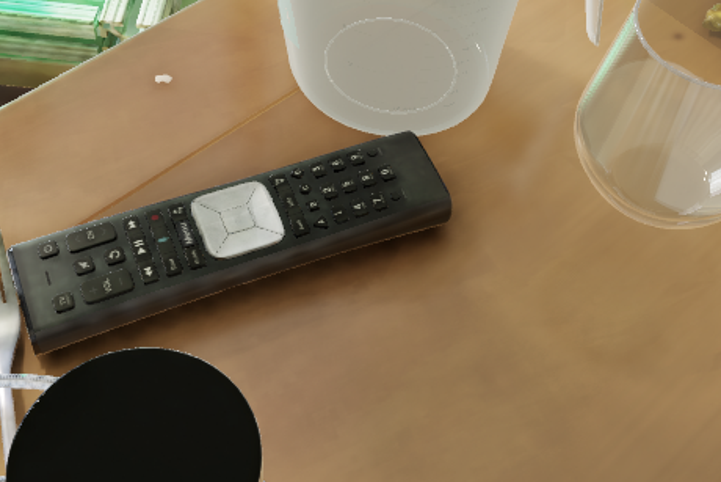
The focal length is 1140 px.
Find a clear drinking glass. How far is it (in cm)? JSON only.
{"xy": [718, 138], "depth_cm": 46.9}
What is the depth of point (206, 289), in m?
0.48
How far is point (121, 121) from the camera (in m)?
0.56
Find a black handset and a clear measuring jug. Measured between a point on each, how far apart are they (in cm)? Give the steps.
Black handset: at (177, 253), depth ≈ 48.0 cm
Clear measuring jug: at (428, 16), depth ≈ 48.4 cm
Offset across the image ≈ 14.6 cm
Depth offset = 48.4 - 48.0 = 0.4 cm
Distance = sqrt(offset across the image^2 + depth offset^2) = sqrt(14.6^2 + 0.4^2) = 14.6 cm
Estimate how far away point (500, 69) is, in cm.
60.2
